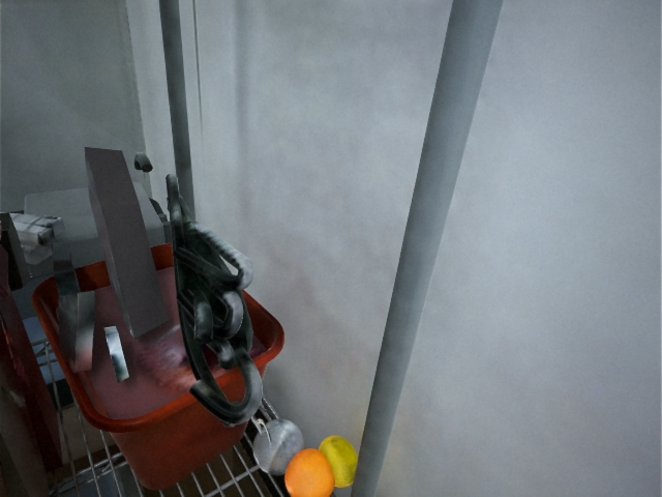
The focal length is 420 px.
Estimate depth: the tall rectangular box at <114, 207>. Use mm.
432 mm
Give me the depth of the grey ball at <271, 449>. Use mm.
501 mm
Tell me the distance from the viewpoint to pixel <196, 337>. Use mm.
317 mm
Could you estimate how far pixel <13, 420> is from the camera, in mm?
402 mm
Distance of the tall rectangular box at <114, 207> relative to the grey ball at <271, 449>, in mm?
331 mm
